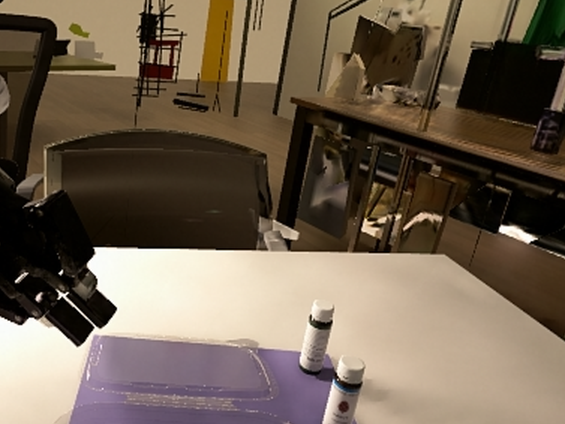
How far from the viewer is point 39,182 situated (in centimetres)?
107.0

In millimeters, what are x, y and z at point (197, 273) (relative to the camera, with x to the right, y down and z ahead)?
(-120, 85, 712)

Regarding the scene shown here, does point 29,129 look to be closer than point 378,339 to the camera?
No

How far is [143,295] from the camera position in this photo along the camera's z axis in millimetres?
631

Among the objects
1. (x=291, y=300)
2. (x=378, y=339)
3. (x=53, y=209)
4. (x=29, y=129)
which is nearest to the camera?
(x=53, y=209)

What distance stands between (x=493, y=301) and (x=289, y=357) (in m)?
0.38

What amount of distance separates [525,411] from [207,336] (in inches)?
13.19

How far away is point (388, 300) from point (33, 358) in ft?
1.54

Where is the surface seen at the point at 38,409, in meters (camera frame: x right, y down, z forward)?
(-0.212, 0.171, 0.432)

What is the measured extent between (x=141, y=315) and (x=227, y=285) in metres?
0.14

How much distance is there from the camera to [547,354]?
27.70 inches

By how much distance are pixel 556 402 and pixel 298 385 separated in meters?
0.28

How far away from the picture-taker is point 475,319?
750 millimetres

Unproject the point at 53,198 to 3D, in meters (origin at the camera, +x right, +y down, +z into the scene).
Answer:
(-0.163, -0.009, 0.348)

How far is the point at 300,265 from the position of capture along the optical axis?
0.80 meters

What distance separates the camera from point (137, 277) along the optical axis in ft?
2.19

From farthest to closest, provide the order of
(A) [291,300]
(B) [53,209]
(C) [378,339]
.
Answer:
(A) [291,300]
(C) [378,339]
(B) [53,209]

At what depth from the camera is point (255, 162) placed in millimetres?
1041

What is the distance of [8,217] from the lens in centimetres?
35.3

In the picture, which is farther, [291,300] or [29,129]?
[29,129]

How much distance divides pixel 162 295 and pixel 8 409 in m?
0.24

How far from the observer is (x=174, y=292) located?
2.143 feet

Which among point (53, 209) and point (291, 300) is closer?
point (53, 209)
